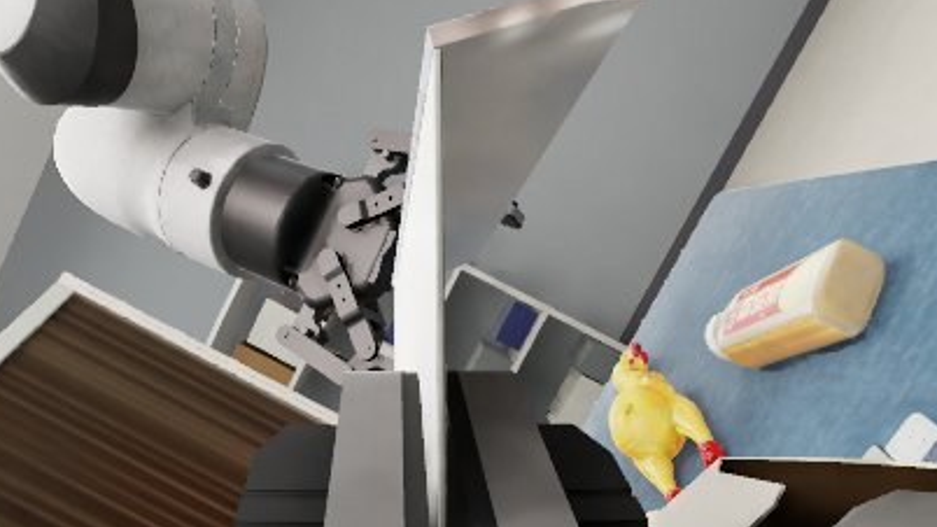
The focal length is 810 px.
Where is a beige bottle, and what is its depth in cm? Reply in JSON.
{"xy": [826, 283], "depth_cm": 52.2}
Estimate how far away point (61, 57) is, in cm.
43.1
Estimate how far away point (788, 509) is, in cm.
14.1
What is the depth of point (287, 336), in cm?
46.4
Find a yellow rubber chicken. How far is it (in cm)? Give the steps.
Position in the image: (637, 413)
Edge pixels: (622, 449), (681, 396)
Apparent size = √((681 − 622)² + (449 − 396)²) = 79 px
Actual size ≈ 7.0 cm
Distance from the camera = focal length × actual size ÷ apparent size = 810 × 7.0 ÷ 79 = 71.8 cm
